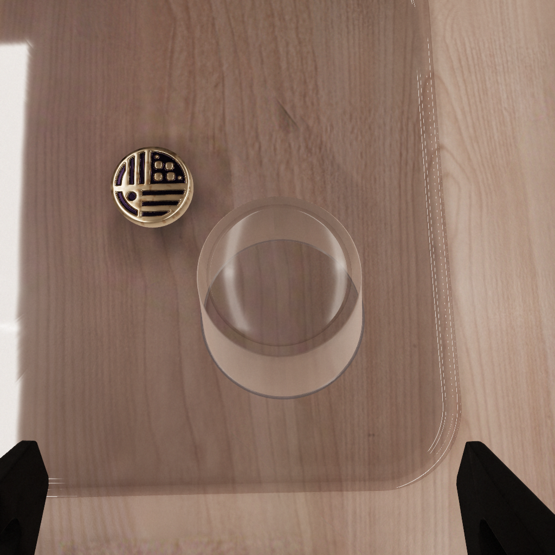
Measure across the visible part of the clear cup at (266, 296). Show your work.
Physical size ≈ 4.5 cm
Edge pixels: (199, 296), (361, 296)
Size in the image = 361 - 199 = 162 px
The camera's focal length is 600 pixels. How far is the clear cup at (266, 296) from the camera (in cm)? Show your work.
Depth = focal length * physical size / size in the image = 600 * 4.5 / 162 = 16.7 cm
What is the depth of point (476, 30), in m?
0.290
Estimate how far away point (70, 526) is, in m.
0.251
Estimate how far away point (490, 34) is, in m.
0.290
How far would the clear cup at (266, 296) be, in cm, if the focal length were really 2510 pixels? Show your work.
Depth = focal length * physical size / size in the image = 2510 * 4.5 / 162 = 69.7 cm
